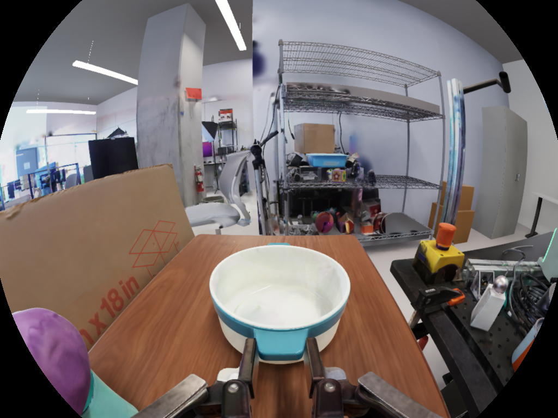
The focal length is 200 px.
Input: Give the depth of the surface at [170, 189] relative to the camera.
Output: about 38.9 cm
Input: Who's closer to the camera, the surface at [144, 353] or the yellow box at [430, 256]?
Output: the surface at [144, 353]
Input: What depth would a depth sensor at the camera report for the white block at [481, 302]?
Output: about 14.2 cm
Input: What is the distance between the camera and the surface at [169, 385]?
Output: about 10.1 cm
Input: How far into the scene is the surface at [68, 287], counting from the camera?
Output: about 11.9 cm
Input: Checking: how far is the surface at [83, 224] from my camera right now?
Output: about 16.2 cm
